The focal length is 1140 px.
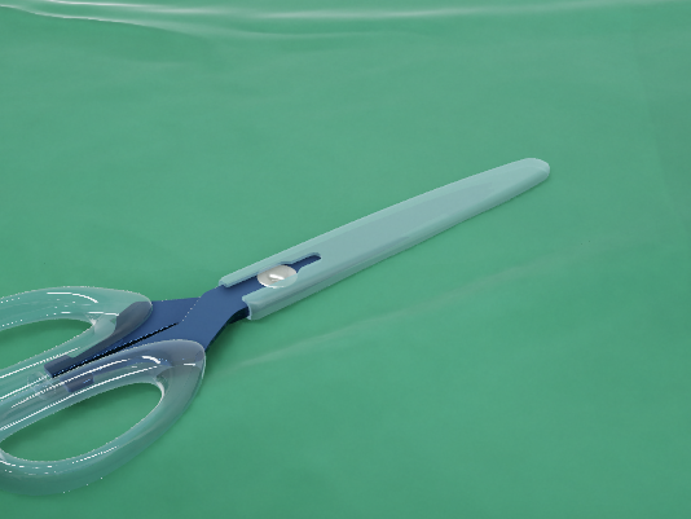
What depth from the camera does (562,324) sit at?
276mm

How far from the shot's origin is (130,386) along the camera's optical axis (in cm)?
25.8

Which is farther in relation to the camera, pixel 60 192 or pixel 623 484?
pixel 60 192

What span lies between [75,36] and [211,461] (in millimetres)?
218

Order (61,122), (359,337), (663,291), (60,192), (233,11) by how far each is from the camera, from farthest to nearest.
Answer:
(233,11) → (61,122) → (60,192) → (663,291) → (359,337)

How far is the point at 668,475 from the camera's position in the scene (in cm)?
23.4

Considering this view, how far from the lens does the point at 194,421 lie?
24.2cm

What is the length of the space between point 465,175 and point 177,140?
88mm

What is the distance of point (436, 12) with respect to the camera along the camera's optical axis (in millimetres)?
437

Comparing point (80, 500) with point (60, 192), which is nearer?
point (80, 500)

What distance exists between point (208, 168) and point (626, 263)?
0.404ft

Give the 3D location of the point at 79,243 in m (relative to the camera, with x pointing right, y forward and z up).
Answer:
(-0.070, 0.304, 0.004)

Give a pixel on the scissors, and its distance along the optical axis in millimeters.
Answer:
[38,388], 245 millimeters

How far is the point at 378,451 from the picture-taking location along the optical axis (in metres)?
0.242

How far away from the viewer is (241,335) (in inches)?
10.69

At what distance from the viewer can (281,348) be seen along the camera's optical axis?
266 mm

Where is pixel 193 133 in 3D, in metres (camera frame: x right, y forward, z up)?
(-0.047, 0.352, 0.038)

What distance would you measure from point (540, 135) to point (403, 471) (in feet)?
0.507
